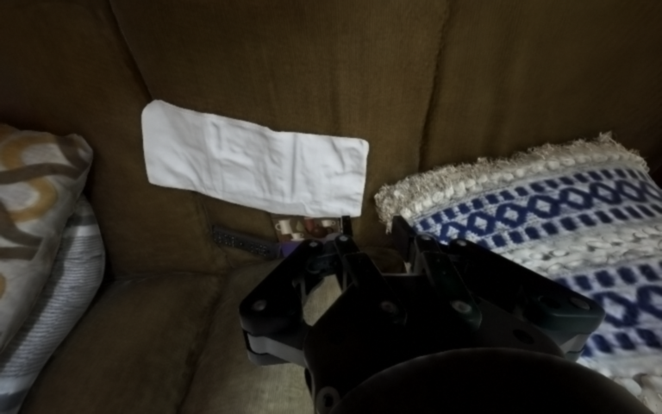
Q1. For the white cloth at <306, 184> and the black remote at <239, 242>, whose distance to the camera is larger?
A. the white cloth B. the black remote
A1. B. the black remote

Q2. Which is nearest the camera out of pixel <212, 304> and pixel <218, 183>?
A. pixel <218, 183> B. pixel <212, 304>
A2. A. pixel <218, 183>

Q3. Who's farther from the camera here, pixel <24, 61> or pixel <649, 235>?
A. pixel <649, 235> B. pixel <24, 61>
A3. B. pixel <24, 61>

